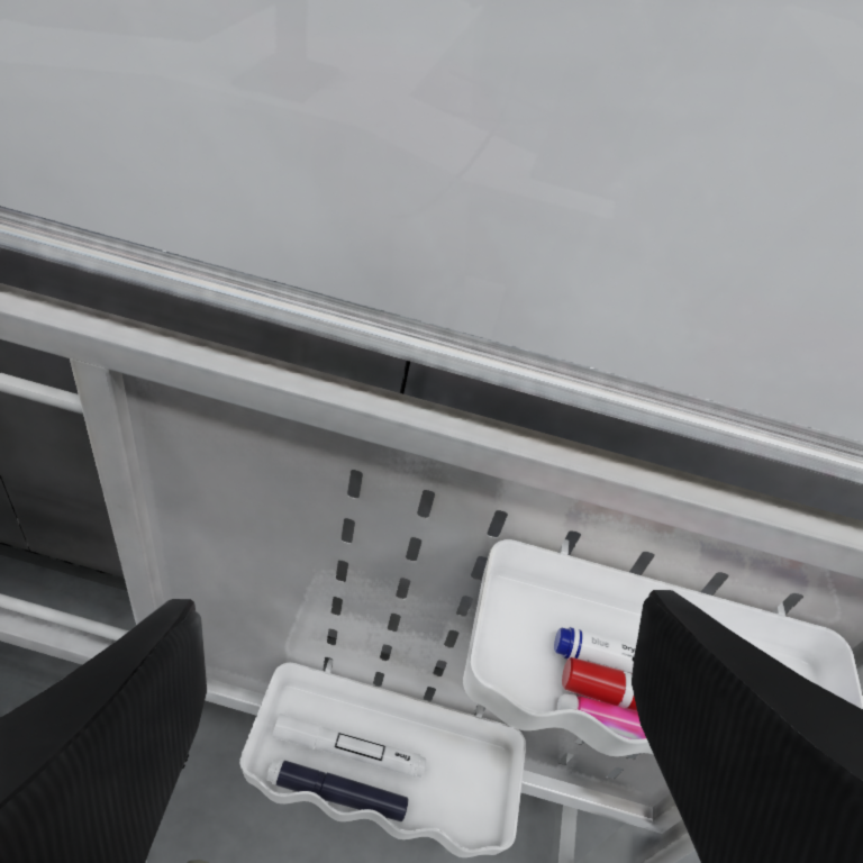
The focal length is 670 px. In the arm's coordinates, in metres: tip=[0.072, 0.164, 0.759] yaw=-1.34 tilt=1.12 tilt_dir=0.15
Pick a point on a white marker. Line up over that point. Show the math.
White marker: pixel (347, 743)
Where the gripper would land: below the image
Gap right in the image ≈ 0.015 m
Gap up in the image ≈ 0.130 m
Image right, in the arm's axes = (cos(yaw), sin(yaw)) = (cos(-1.34), sin(-1.34)) = (0.229, -0.973)
Image up, in the arm's axes = (-sin(yaw), cos(yaw)) = (0.973, 0.229)
Move = gap right × image right + gap up × image up = 0.015 × (0.229, -0.973) + 0.130 × (0.973, 0.229) = (0.130, 0.015) m
Goal = tip + move = (0.072, 0.164) + (0.130, 0.015) = (0.202, 0.179) m
Distance to move = √(0.130² + 0.015²) = 0.131 m
Already lined up (within 0.02 m)? 0.131 ≥ 0.02, so no
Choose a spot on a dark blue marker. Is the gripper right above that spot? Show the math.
Dark blue marker: pixel (390, 801)
Where the gripper would land: below the image
Gap right in the image ≈ 0.048 m
Gap up in the image ≈ 0.092 m
Image right, in the arm's axes = (cos(yaw), sin(yaw)) = (cos(-1.34), sin(-1.34)) = (0.229, -0.973)
Image up, in the arm's axes = (-sin(yaw), cos(yaw)) = (0.973, 0.229)
Move = gap right × image right + gap up × image up = 0.048 × (0.229, -0.973) + 0.092 × (0.973, 0.229) = (0.101, -0.026) m
Goal = tip + move = (0.072, 0.164) + (0.101, -0.026) = (0.173, 0.138) m
Distance to move = √(0.101² + (-0.026)²) = 0.104 m
Lined up (within 0.02 m)? 0.104 ≥ 0.02, so no
